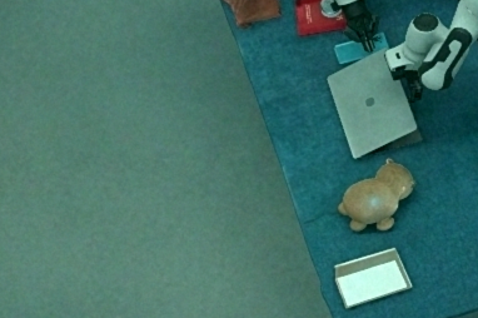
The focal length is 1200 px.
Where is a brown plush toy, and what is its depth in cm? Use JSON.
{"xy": [363, 198], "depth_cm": 343.1}
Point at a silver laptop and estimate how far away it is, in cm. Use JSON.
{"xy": [378, 120], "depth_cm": 360.9}
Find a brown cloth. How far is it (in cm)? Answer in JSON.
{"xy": [248, 3], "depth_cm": 391.0}
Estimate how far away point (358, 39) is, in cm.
370.5
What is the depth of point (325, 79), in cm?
375.8
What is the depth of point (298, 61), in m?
3.80
